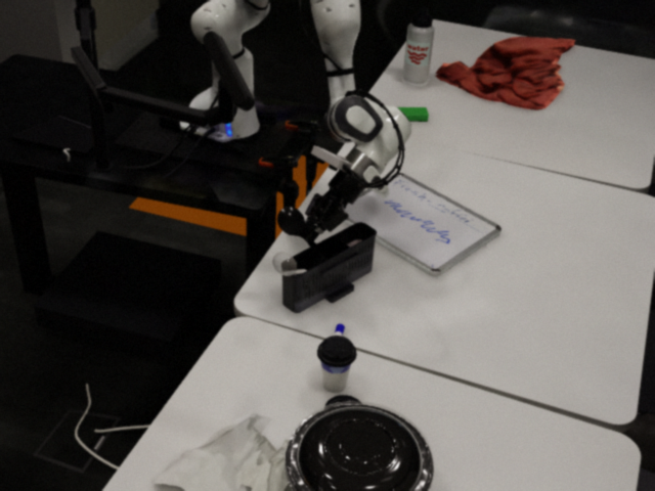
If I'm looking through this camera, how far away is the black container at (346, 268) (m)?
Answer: 2.06 meters.
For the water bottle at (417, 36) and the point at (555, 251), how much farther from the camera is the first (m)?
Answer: 0.57 meters.
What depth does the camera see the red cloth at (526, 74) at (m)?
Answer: 3.02 meters.
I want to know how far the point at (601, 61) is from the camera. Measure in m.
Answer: 3.16 meters.
